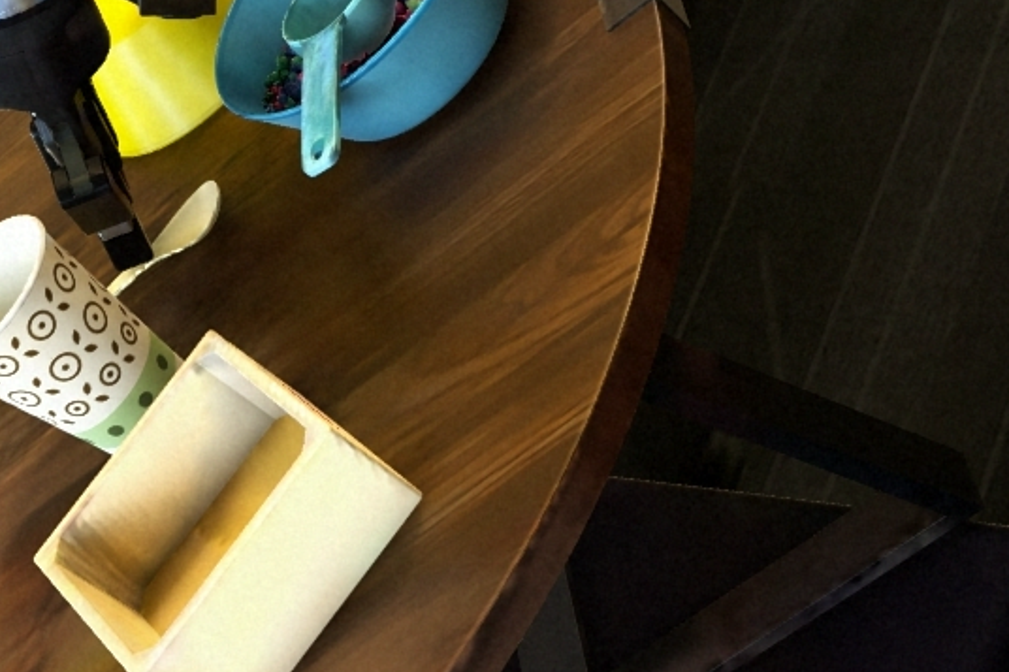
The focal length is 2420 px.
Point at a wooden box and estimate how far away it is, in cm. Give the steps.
Location: (275, 516)
Endpoints: (123, 666), (319, 410)
Apparent size = √((319 − 123)² + (666 − 410)²) = 322 px
Real size ≈ 13.4 cm
Distance = focal length × real size / apparent size = 2420 × 13.4 / 322 = 100.7 cm
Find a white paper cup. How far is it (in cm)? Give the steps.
Location: (104, 354)
Endpoints: (3, 398), (95, 278)
Apparent size = √((95 − 3)² + (398 − 278)²) = 151 px
Real size ≈ 7.3 cm
Distance = focal length × real size / apparent size = 2420 × 7.3 / 151 = 117.0 cm
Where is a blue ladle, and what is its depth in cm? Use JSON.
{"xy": [332, 2], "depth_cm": 123.2}
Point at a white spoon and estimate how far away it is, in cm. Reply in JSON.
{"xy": [208, 208], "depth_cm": 129.7}
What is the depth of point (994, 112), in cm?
255.8
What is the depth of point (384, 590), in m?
1.029
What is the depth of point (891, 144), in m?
2.633
